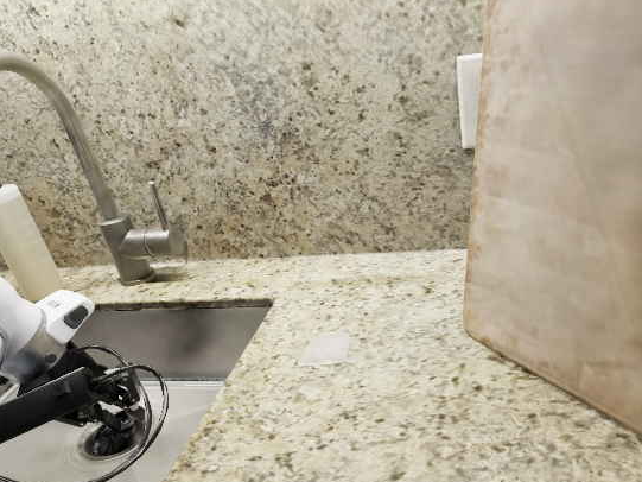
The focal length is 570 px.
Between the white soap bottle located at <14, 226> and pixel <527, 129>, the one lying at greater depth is the white soap bottle located at <14, 226>.
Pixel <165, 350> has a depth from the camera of 927 mm.
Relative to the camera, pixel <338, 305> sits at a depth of 769 mm.
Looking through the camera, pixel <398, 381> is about 598 mm away.
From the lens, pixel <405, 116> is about 791 mm away.
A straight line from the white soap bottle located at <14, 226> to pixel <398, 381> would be 638 mm long.
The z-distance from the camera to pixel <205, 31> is 818 mm.
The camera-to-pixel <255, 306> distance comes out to 851 mm.
